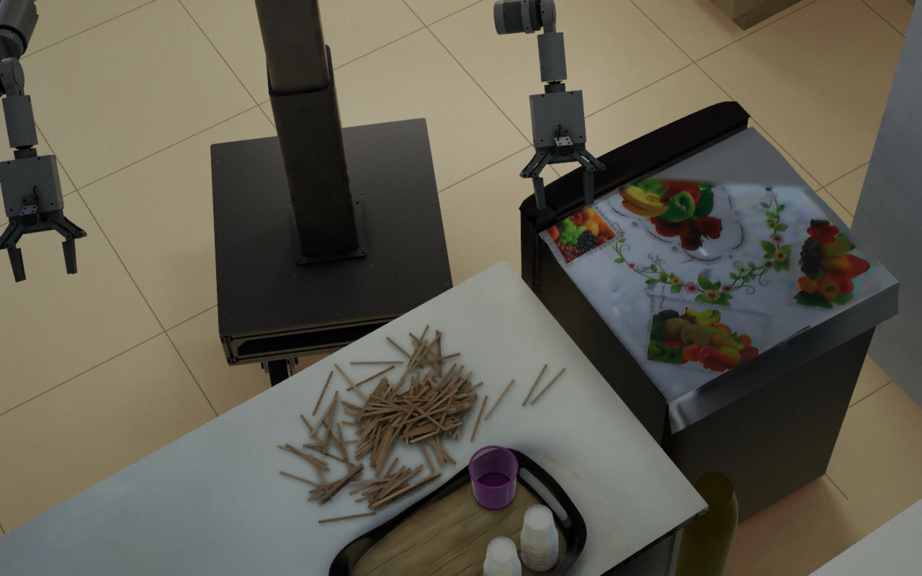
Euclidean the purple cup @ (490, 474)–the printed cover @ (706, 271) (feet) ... 2.0
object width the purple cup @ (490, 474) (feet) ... 0.3
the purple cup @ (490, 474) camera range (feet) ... 9.2
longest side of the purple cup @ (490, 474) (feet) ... 0.4
